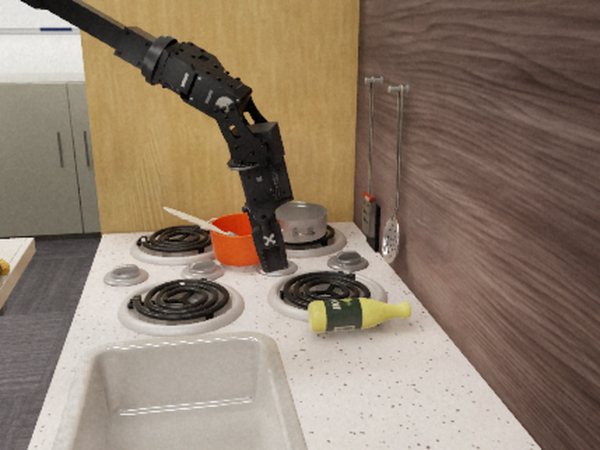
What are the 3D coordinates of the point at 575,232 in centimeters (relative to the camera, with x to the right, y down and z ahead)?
(18.5, 0.5, 43.4)

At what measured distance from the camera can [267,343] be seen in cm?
64.5

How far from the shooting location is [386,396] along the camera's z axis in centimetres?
56.0

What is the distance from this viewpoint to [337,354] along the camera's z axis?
63.0 centimetres

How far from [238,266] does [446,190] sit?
306 millimetres

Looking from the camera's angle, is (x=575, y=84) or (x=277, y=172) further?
(x=277, y=172)

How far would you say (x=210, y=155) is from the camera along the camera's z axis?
3.174ft

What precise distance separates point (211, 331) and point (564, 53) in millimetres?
425

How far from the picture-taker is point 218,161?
0.972 meters

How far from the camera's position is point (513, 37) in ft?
1.656

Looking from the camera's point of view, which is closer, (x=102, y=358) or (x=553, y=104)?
(x=553, y=104)

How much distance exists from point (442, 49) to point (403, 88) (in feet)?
0.336

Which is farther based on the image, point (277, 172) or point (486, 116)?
point (277, 172)

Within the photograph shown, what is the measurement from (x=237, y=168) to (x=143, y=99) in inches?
14.19

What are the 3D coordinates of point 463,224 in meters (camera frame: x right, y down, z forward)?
(0.155, 0.000, 0.614)

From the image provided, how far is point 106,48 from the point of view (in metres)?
0.899

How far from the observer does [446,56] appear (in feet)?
2.085
